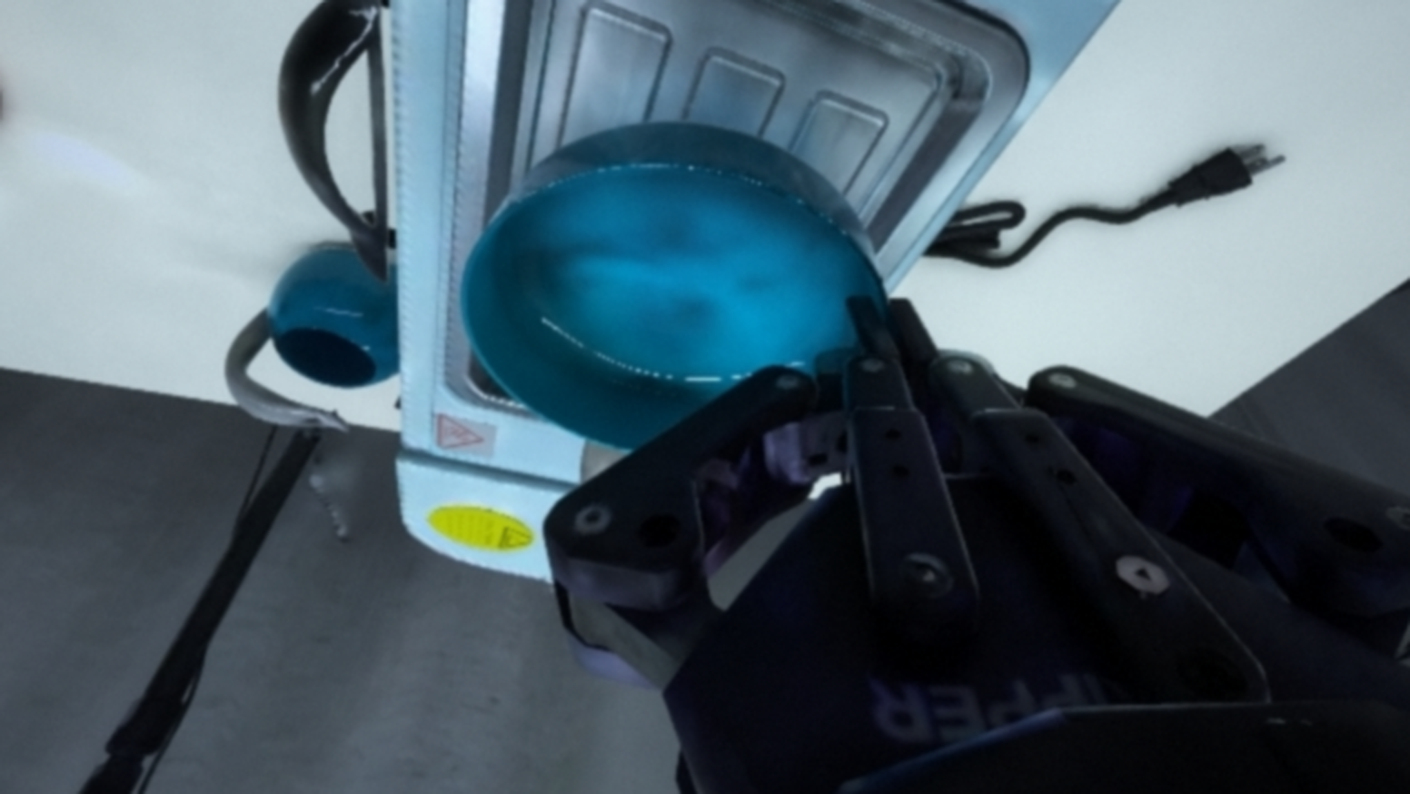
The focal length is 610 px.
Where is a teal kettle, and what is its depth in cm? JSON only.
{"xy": [352, 332], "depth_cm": 45.5}
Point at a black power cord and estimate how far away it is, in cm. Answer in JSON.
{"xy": [1182, 190], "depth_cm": 41.6}
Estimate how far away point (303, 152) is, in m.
0.199
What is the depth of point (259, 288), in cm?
51.7
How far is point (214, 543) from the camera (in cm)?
75.5
